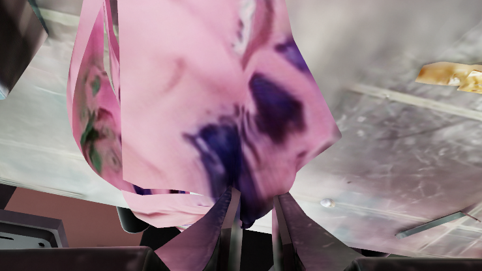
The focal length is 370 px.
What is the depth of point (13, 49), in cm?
19.3
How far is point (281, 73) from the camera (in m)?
0.135
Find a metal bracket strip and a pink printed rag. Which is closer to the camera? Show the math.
Metal bracket strip: pixel (449, 219), depth ≈ 35.6 cm
Pink printed rag: pixel (179, 111), depth ≈ 12.7 cm
Compare the depths: 12.7 < 35.6
Closer: pink printed rag
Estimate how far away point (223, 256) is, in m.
0.089
